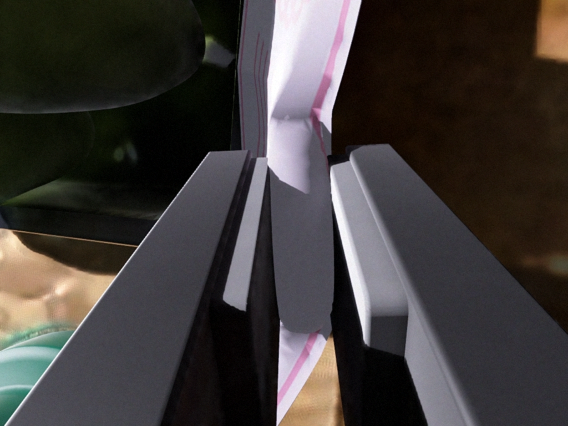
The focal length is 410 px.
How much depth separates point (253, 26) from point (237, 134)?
2.7 centimetres
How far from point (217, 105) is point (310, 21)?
13.2 centimetres
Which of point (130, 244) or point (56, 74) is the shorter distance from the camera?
Point (56, 74)
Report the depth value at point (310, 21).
6.2 centimetres
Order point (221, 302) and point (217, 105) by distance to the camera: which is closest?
Point (221, 302)
